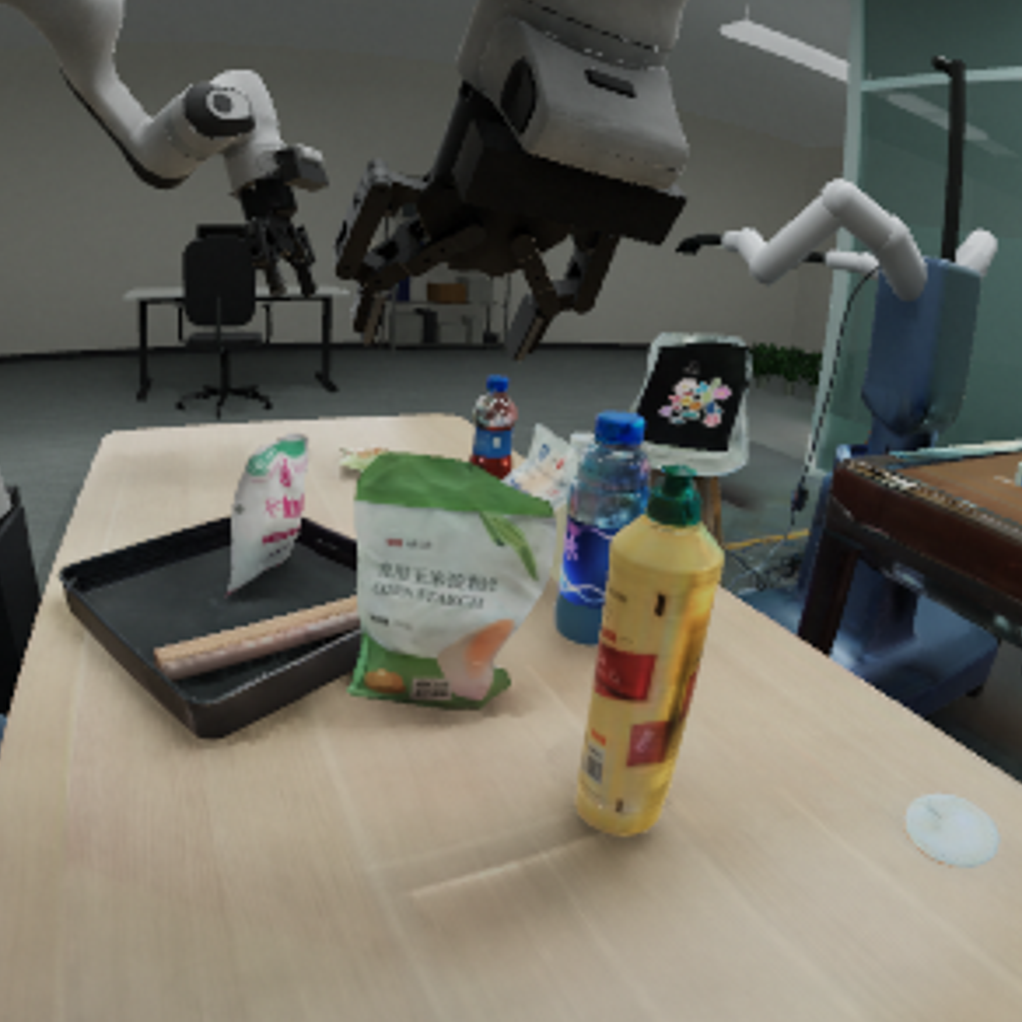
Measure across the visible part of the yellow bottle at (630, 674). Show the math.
Physical size ≈ 5.6 cm
Endpoints: (595, 669), (696, 684)
Apparent size = √((696 - 595)² + (684 - 669)²) = 102 px
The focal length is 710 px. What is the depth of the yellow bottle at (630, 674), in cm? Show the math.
Distance from the camera = focal length · physical size / apparent size = 710 · 5.6 / 102 = 39.0 cm
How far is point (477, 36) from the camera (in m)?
0.26
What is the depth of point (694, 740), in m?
0.48
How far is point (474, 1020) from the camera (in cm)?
25.8
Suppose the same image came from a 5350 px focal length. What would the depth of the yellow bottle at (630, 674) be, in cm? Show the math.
Distance from the camera = focal length · physical size / apparent size = 5350 · 5.6 / 102 = 293.7 cm
